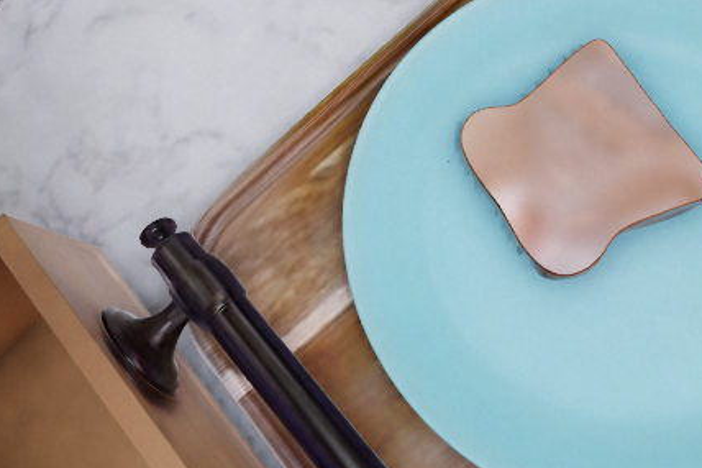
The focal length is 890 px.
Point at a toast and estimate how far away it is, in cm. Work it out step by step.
Position in the image: (563, 191)
Endpoints: (498, 212), (662, 112)
Apparent size = sqrt((662 - 498)**2 + (212 - 112)**2) = 192 px
Physical size ~ 8.9 cm
Distance = focal length * physical size / apparent size = 890 * 8.9 / 192 = 41.3 cm
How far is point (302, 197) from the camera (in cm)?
46.7
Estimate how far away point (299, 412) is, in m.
0.36
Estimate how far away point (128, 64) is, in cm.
53.3
